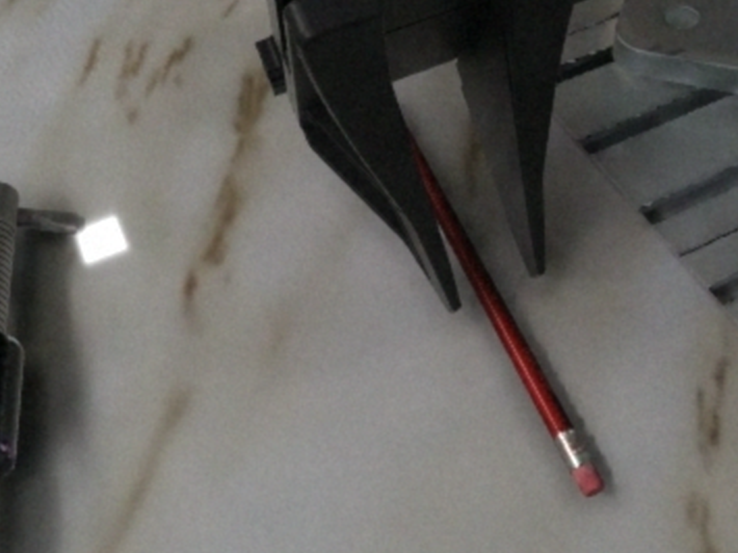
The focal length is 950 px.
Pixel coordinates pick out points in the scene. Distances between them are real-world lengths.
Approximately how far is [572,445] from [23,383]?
0.179 metres

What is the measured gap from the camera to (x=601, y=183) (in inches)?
13.64

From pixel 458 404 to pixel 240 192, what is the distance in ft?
0.401

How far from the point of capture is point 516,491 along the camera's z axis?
28.2 cm

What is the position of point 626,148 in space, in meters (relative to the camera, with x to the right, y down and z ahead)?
(0.099, -0.049, 0.356)

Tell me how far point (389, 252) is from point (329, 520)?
0.099 meters

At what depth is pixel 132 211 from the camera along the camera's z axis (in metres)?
0.364

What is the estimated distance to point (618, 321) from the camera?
31.2 centimetres

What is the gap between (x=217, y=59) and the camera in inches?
16.12

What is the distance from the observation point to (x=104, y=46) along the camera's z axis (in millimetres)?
422

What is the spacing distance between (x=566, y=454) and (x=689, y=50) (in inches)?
6.90

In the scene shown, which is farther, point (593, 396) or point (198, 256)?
point (198, 256)

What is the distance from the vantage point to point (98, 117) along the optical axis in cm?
39.6

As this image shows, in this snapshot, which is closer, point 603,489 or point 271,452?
point 603,489

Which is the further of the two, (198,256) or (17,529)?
(198,256)

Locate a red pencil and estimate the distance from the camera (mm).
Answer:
(581, 468), 276 mm

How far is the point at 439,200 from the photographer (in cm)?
34.1

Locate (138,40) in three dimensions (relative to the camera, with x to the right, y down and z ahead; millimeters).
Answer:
(-99, -102, 422)
